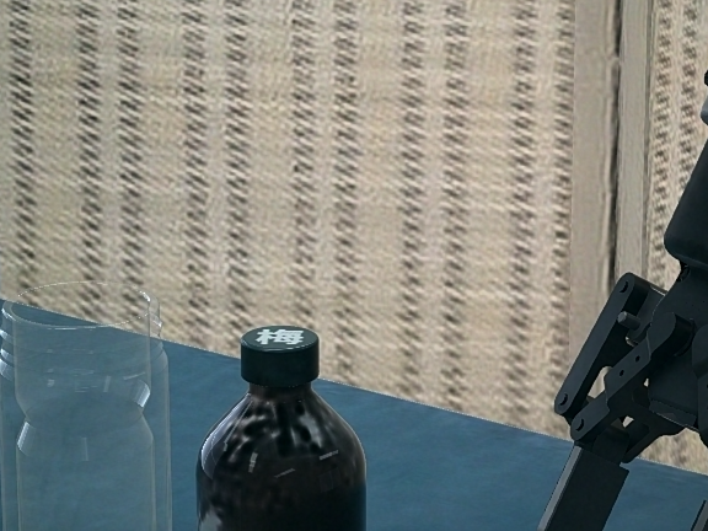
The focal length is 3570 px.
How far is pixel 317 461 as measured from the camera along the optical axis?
4.375 ft

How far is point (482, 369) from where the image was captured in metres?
2.062

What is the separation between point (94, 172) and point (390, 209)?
182 millimetres

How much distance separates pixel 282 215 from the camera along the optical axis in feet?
6.796

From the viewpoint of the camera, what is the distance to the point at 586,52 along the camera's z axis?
1.982m

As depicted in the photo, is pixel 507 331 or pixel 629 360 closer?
pixel 629 360

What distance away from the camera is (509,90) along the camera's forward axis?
2.006m

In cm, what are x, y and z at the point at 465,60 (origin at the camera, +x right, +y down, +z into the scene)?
(6.3, -11.5, 200.9)

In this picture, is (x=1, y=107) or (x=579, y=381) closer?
(x=579, y=381)

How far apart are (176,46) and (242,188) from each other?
91 mm

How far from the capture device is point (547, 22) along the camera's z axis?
78.24 inches

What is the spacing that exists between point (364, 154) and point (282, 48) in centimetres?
7.7

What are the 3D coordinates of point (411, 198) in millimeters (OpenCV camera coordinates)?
(33, -38, 2044)

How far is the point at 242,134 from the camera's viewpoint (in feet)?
6.771

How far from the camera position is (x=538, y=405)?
6.751 ft

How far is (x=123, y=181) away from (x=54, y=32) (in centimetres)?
9.6

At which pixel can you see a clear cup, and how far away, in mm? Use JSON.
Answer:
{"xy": [106, 478], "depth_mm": 1388}
